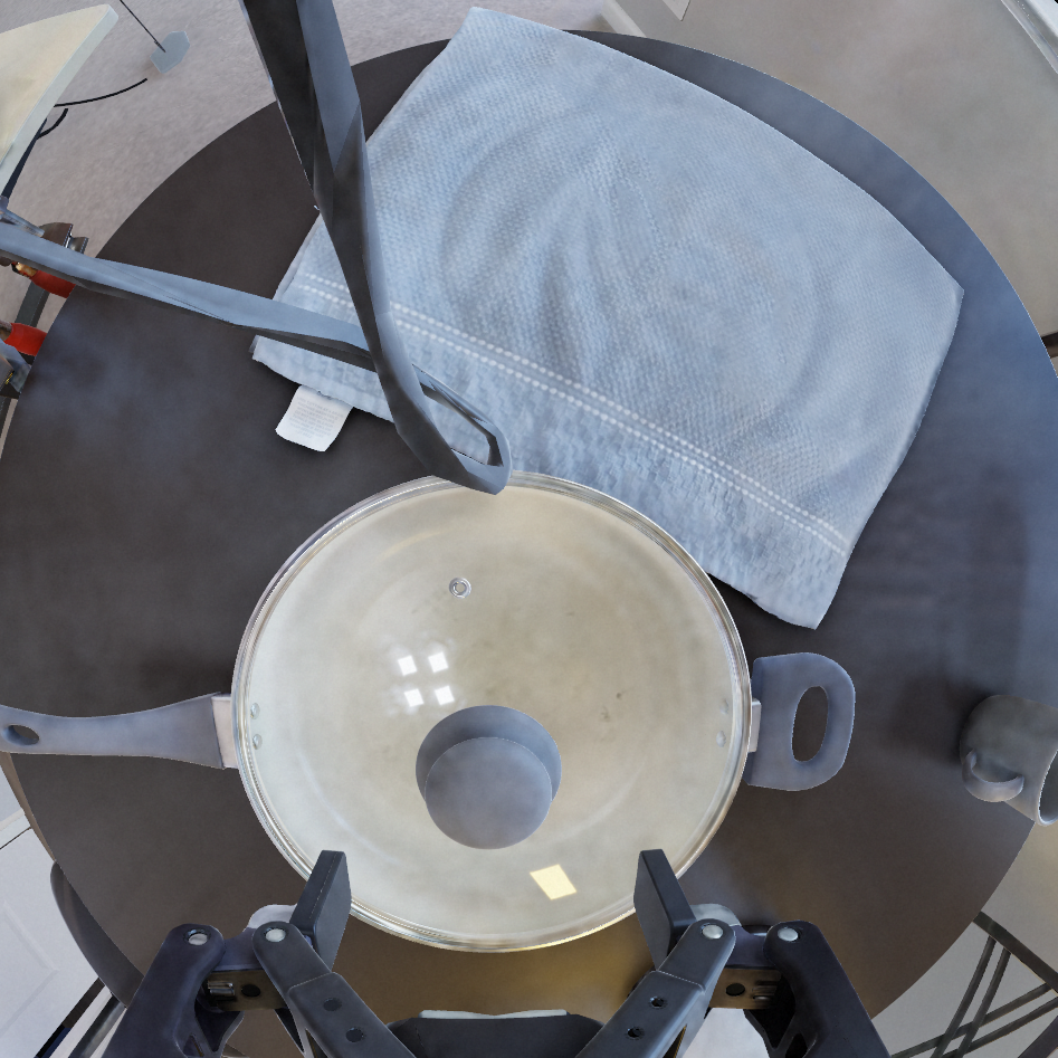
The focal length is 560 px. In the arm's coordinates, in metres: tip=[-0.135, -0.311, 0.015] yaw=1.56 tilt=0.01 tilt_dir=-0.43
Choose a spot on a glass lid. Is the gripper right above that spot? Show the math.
Glass lid: at (560, 752)
Going straight down, the gripper lands at: (491, 788)
Error right in the picture ~ 0.032 m
Error up in the picture ~ 0.000 m
Picture right, in the arm's axes = (cos(yaw), sin(yaw)) = (cos(1.56), sin(1.56)) = (0.011, 1.000)
Picture up, in the arm's axes = (-sin(yaw), cos(yaw)) = (-1.000, 0.011)
Move = error right * picture right + error up * picture up = 0.032 * (0.011, 1.000) + 0.000 * (-1.000, 0.011) = (0.000, 0.032) m
New position = tip + move = (-0.135, -0.311) + (0.000, 0.032) = (-0.135, -0.279) m
Distance to move = sqrt(0.000**2 + 0.032**2) = 0.032 m
Lined up (within 0.02 m)? 0.032 >= 0.02, so no
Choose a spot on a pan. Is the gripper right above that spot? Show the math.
Pan: at (175, 736)
Going straight down, the gripper lands at: (491, 788)
Error right in the picture ~ -0.176 m
Error up in the picture ~ -0.015 m (measured parallel to the ground, though from here the point appears above the landing spot)
Picture right, in the arm's axes = (cos(yaw), sin(yaw)) = (cos(1.56), sin(1.56)) = (0.011, 1.000)
Picture up, in the arm's axes = (-sin(yaw), cos(yaw)) = (-1.000, 0.011)
Move = error right * picture right + error up * picture up = -0.176 * (0.011, 1.000) + (-0.015) * (-1.000, 0.011) = (0.013, -0.176) m
New position = tip + move = (-0.135, -0.311) + (0.013, -0.176) = (-0.122, -0.487) m
Distance to move = sqrt(0.013**2 + (-0.176)**2) = 0.176 m
Lined up (within 0.02 m)? 0.176 >= 0.02, so no
